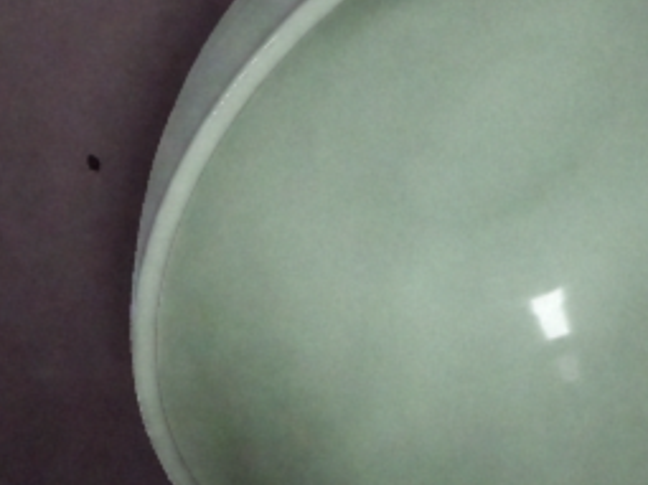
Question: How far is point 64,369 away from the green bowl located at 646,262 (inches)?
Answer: 4.4 inches

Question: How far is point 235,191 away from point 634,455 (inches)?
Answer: 3.5 inches

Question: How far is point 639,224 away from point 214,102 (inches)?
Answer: 4.6 inches

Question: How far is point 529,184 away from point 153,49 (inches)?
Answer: 2.9 inches

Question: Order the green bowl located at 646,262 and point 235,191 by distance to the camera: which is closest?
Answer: point 235,191

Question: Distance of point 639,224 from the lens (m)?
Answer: 0.231 metres

